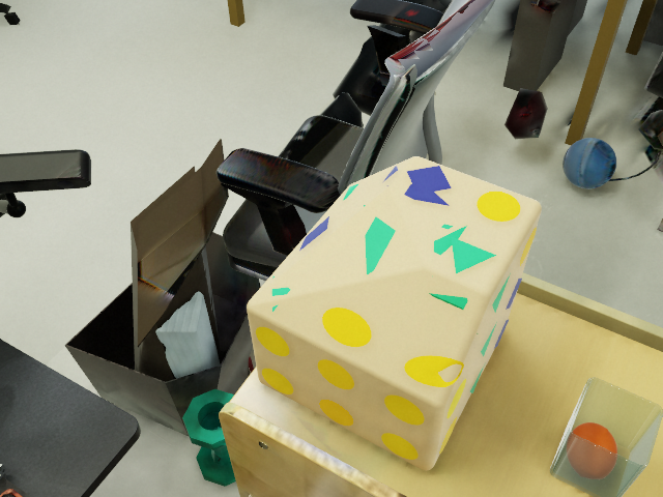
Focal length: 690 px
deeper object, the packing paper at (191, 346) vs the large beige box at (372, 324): packing paper
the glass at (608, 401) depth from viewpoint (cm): 57.3
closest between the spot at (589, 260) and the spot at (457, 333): spot at (457, 333)
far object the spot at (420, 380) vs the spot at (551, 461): spot at (551, 461)
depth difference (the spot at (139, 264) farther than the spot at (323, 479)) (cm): 77.0
